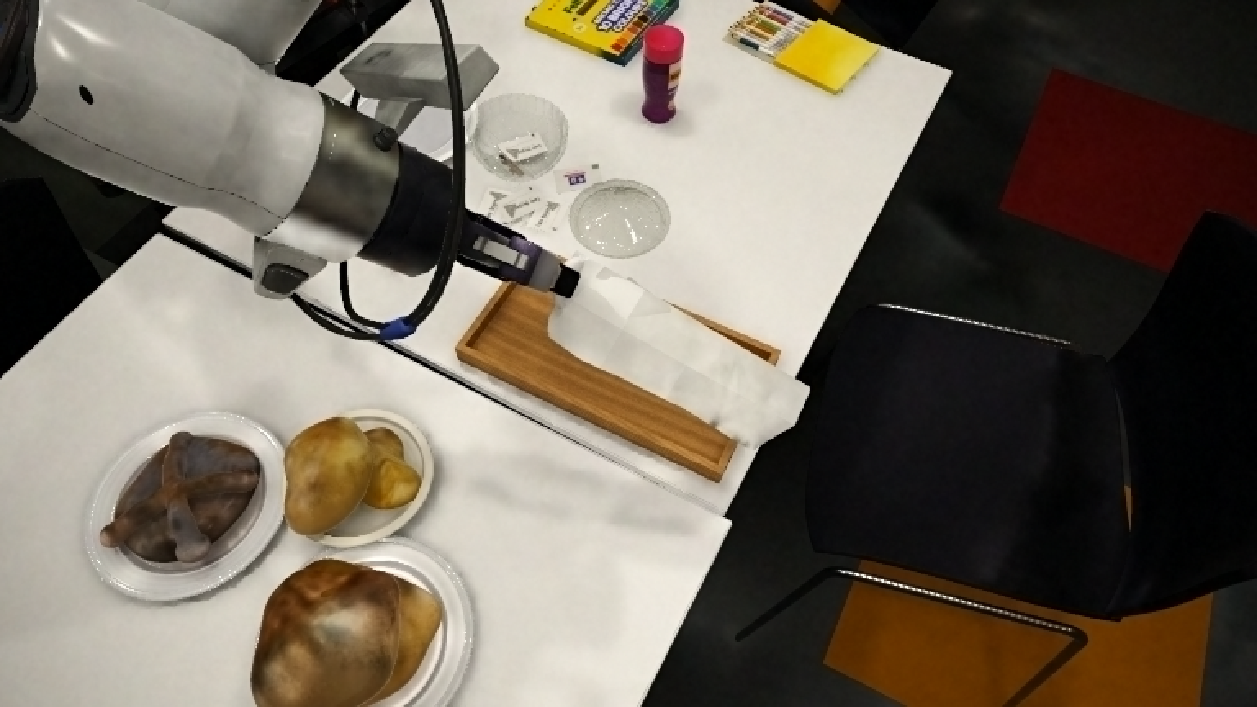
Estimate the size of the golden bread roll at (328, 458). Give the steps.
Actual size ≈ 10.1 cm
Edges: (327, 419), (331, 528)
Size in pixels = √((331 − 327)² + (528 − 419)²) = 109 px
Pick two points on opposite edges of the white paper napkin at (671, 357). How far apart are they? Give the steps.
Actual size ≈ 6.7 cm
Edges: (653, 393), (692, 319)
Size in pixels = √((692 − 653)² + (393 − 319)²) = 84 px
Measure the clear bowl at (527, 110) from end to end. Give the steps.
Actual size ≈ 12.5 cm
Edges: (468, 138), (567, 138)
Size in pixels = 567 − 468 = 99 px
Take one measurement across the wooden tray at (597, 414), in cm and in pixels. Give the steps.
Actual size ≈ 30.0 cm
Edges: (461, 349), (721, 474)
Size in pixels = √((721 − 461)² + (474 − 349)²) = 288 px
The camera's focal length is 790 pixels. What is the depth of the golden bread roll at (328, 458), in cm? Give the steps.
Depth = focal length × actual size / size in pixels = 790 × 10.1 / 109 = 73.2 cm
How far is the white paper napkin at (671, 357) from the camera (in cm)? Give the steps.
Depth = focal length × actual size / size in pixels = 790 × 6.7 / 84 = 63.0 cm
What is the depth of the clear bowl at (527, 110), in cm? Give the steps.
Depth = focal length × actual size / size in pixels = 790 × 12.5 / 99 = 99.7 cm
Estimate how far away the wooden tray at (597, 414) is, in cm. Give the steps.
Depth = focal length × actual size / size in pixels = 790 × 30.0 / 288 = 82.3 cm
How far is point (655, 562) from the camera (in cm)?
75.1
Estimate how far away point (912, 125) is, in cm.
106.6
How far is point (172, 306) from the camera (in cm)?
88.7
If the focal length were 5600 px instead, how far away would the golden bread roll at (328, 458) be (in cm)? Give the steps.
Depth = focal length × actual size / size in pixels = 5600 × 10.1 / 109 = 518.9 cm
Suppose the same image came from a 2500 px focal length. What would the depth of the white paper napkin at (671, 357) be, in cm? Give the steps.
Depth = focal length × actual size / size in pixels = 2500 × 6.7 / 84 = 199.4 cm
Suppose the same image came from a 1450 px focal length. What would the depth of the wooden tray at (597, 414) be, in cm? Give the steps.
Depth = focal length × actual size / size in pixels = 1450 × 30.0 / 288 = 151.0 cm
